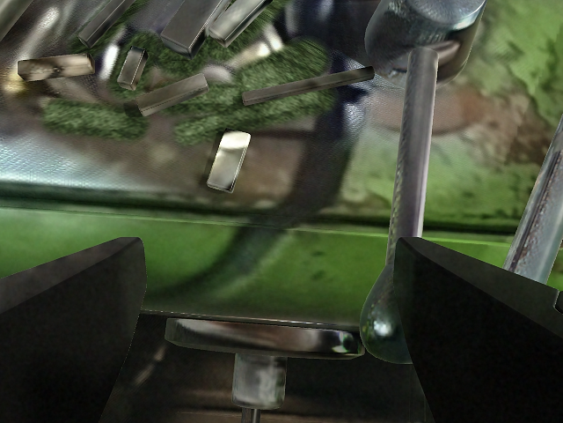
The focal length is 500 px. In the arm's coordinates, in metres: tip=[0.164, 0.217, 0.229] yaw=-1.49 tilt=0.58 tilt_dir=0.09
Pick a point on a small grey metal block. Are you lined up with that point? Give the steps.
Small grey metal block: pixel (134, 67)
Going straight down, the gripper lands at: (281, 310)
Gap right in the picture ~ -0.079 m
Gap up in the picture ~ 0.128 m
Picture right, in the arm's axes = (cos(yaw), sin(yaw)) = (cos(-1.49), sin(-1.49)) = (0.081, -0.997)
Picture up, in the arm's axes = (-sin(yaw), cos(yaw)) = (0.997, 0.081)
Move = gap right * picture right + gap up * picture up = -0.079 * (0.081, -0.997) + 0.128 * (0.997, 0.081) = (0.121, 0.089) m
Goal = tip + move = (0.164, 0.217) + (0.121, 0.089) = (0.285, 0.306) m
Length of the move = sqrt(0.121**2 + 0.089**2) = 0.150 m
Lined up (within 0.02 m)? 0.150 >= 0.02, so no
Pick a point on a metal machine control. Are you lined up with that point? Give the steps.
Metal machine control: pixel (252, 389)
Going straight down, the gripper lands at: (281, 310)
Gap right in the picture ~ -0.023 m
Gap up in the picture ~ -0.055 m
Picture right, in the arm's axes = (cos(yaw), sin(yaw)) = (cos(-1.49), sin(-1.49)) = (0.081, -0.997)
Picture up, in the arm's axes = (-sin(yaw), cos(yaw)) = (0.997, 0.081)
Move = gap right * picture right + gap up * picture up = -0.023 * (0.081, -0.997) + (-0.055) * (0.997, 0.081) = (-0.057, 0.018) m
Goal = tip + move = (0.164, 0.217) + (-0.057, 0.018) = (0.107, 0.235) m
Length of the move = sqrt((-0.057)**2 + 0.018**2) = 0.060 m
Lined up (within 0.02 m)? 0.060 >= 0.02, so no
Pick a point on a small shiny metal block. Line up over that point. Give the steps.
Small shiny metal block: pixel (233, 155)
Going straight down, the gripper lands at: (281, 310)
Gap right in the picture ~ -0.024 m
Gap up in the picture ~ 0.077 m
Picture right, in the arm's axes = (cos(yaw), sin(yaw)) = (cos(-1.49), sin(-1.49)) = (0.081, -0.997)
Picture up, in the arm's axes = (-sin(yaw), cos(yaw)) = (0.997, 0.081)
Move = gap right * picture right + gap up * picture up = -0.024 * (0.081, -0.997) + 0.077 * (0.997, 0.081) = (0.075, 0.030) m
Goal = tip + move = (0.164, 0.217) + (0.075, 0.030) = (0.239, 0.247) m
Length of the move = sqrt(0.075**2 + 0.030**2) = 0.081 m
Lined up already (within 0.02 m)? 0.081 >= 0.02, so no
